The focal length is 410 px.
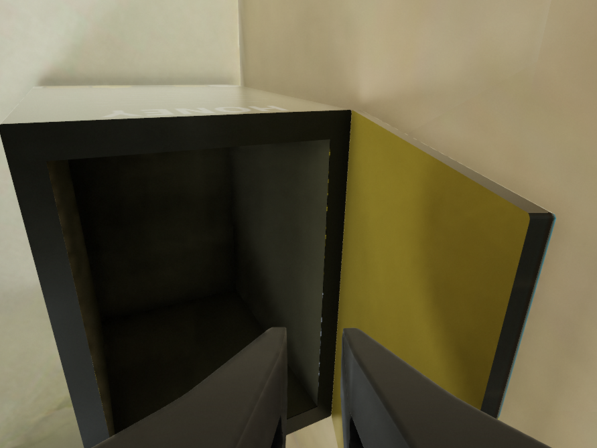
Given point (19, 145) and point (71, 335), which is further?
point (71, 335)

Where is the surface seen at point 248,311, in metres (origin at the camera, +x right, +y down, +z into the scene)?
(-0.031, 0.055, 0.257)

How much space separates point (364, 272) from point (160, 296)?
171mm

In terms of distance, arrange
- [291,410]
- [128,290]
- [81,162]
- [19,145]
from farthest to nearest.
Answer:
[128,290] > [81,162] > [291,410] > [19,145]

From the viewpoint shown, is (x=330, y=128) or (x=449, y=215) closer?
(x=449, y=215)

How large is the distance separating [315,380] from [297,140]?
11.1 centimetres

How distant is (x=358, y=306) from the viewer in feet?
0.44

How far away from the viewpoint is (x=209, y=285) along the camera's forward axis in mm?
271

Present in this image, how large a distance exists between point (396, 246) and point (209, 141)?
0.208 feet

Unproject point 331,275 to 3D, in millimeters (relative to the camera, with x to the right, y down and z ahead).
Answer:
(13, 21, 163)

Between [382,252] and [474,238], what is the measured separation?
0.156 ft

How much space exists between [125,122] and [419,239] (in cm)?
8.2

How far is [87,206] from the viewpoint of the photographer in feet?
0.72

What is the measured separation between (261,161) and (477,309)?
0.503 ft

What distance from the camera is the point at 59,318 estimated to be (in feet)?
0.39

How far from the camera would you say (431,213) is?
0.251 feet

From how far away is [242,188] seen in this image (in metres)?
0.23

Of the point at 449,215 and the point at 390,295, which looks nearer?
the point at 449,215

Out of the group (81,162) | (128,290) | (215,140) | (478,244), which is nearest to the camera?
(478,244)

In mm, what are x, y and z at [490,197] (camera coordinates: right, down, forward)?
(27, -4, 57)

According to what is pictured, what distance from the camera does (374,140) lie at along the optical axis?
0.11 meters

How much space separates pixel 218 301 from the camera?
0.27m

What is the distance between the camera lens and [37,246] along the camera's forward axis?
110mm
